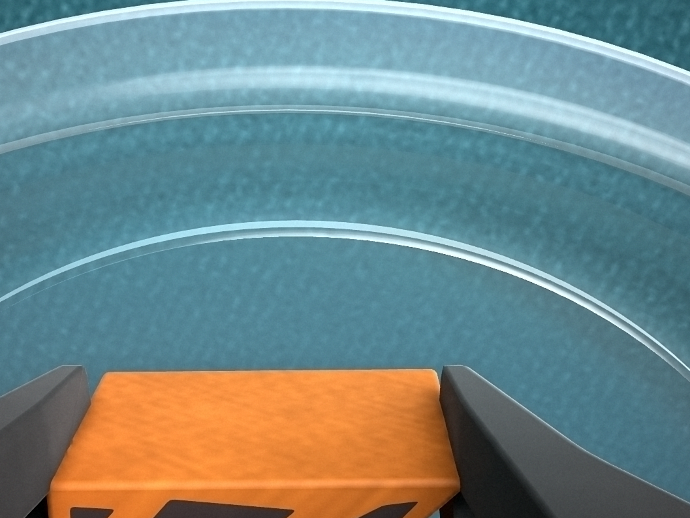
Judging by depth only, is the point at [115, 2] nearer to the viewer than the point at [5, 471]? True or false? Answer: false
Judging by depth only, is the point at [63, 10] nearer to the viewer than the point at [124, 483]? True or false? Answer: false
Judging by depth only, is the point at [444, 418] nearer to the viewer than the point at [583, 27]? True or false? Answer: true
How far is the point at [583, 27] from the point at [444, 418]? Answer: Between the point at [583, 27] and the point at [444, 418], the distance is 5.7 centimetres.
the depth at the point at [287, 411]? Answer: The estimated depth of the point at [287, 411] from the camera is 11.2 centimetres.
